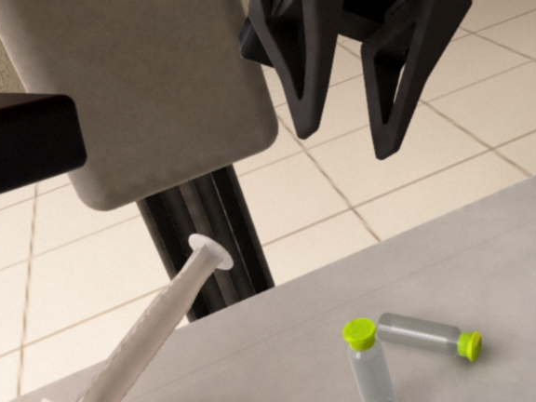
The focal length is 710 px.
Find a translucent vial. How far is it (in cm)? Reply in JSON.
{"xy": [424, 340], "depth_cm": 42.0}
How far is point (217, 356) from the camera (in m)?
0.47
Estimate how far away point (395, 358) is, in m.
0.43
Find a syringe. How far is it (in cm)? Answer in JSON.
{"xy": [175, 305], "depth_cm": 27.1}
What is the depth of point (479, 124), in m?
2.19
